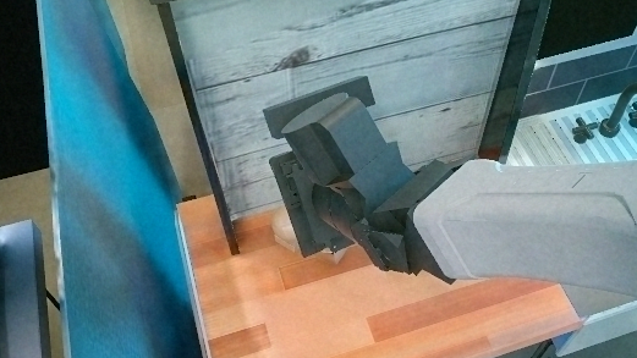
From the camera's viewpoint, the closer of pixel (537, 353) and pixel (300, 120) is pixel (300, 120).
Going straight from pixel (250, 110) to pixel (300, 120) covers 0.160 m.
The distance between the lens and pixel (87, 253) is 0.615 m.
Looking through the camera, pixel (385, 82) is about 0.663 m away.
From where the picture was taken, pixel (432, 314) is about 0.702 m away.
